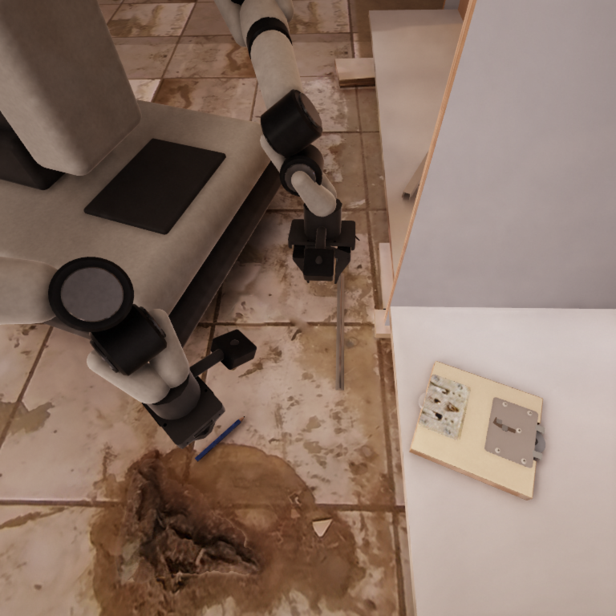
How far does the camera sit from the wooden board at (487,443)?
It's about 503 mm away.

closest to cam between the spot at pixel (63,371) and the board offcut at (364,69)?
the spot at pixel (63,371)

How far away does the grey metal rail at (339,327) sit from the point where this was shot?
It's 704 mm away.

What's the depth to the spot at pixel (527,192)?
Depth: 446 mm.

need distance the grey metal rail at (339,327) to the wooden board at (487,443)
About 299 mm apart.

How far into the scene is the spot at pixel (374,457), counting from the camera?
It's 586 mm away.

